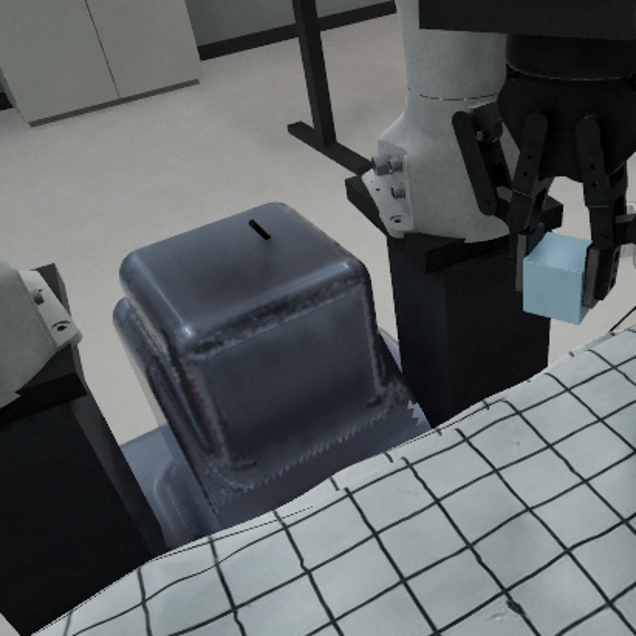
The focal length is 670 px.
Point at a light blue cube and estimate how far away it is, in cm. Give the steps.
Location: (547, 274)
Opposite edges: (554, 318), (558, 233)
Span in the image = √((558 − 554)² + (318 − 233)²) = 85 px
True span ≈ 5.0 cm
Distance = focal length × true span ÷ span in the image = 670 × 5.0 ÷ 85 = 39.4 cm
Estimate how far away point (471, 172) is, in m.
0.38
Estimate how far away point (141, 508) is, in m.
0.76
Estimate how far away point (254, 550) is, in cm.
43.4
